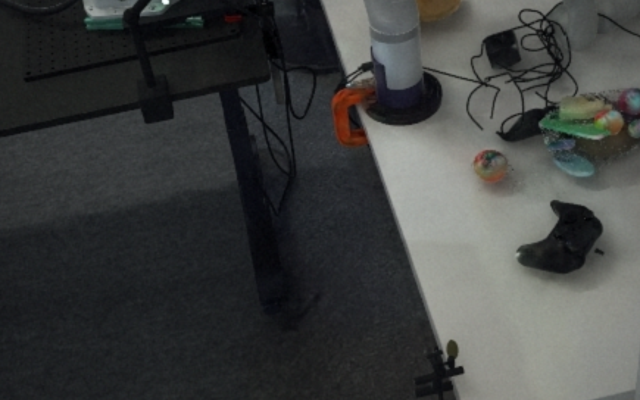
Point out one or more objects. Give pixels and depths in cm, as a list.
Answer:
- small round toy (495, 175): 204.8 cm
- colourful toys (630, 127): 204.9 cm
- black adapter (508, 55): 226.8 cm
- black game controller (576, 221): 193.1 cm

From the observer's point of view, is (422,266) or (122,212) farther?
(122,212)

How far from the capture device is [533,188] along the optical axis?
206.2 centimetres

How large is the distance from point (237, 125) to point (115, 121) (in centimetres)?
81.2

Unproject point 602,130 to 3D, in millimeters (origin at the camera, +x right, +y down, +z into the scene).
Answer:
(496, -123, 2038)

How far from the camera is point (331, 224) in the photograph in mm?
3062

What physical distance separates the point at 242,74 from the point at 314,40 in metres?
1.235

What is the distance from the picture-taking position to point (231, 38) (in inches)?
95.53

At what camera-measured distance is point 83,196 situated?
3242mm

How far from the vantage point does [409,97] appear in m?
2.205

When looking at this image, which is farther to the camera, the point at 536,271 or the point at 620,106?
the point at 620,106

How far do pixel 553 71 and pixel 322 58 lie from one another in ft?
4.381

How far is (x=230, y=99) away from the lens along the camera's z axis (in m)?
2.689

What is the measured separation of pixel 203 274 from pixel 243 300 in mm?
145

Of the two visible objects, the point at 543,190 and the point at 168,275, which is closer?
the point at 543,190

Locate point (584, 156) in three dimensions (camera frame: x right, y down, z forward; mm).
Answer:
(463, -76, 2029)

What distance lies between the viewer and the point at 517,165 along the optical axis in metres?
2.107

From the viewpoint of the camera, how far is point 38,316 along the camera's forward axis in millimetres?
2957
